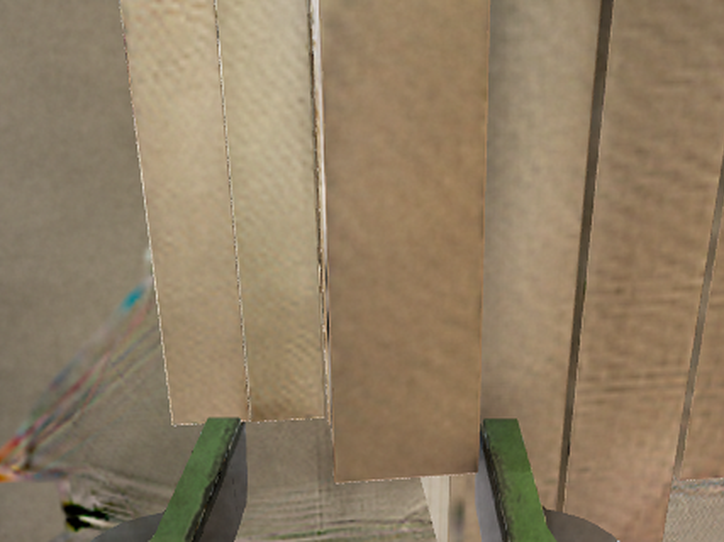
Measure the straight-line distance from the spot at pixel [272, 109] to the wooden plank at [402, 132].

11.4 centimeters

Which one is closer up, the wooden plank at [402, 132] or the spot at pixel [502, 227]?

the wooden plank at [402, 132]

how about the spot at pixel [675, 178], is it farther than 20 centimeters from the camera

nope

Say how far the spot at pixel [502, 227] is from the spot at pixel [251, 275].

11.5 centimeters

